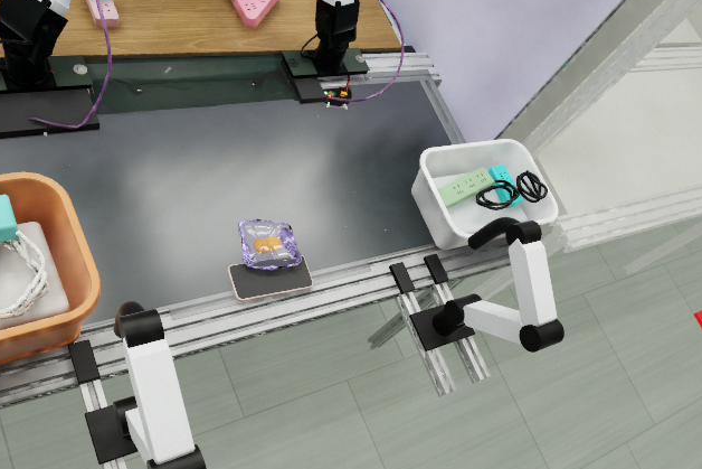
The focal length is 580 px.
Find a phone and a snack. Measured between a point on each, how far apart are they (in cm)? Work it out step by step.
Phone: at (242, 283), depth ≈ 104.3 cm
Snack: at (266, 247), depth ≈ 106.4 cm
Gap across the image ≈ 7.8 cm
Depth gap = 106.4 − 104.3 = 2.1 cm
Distance = √(gap across the image² + depth gap²) = √(7.8² + 2.1²) = 8.1 cm
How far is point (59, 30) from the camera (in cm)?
97.8
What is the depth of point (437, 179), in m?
1.282
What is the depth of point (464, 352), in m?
1.196
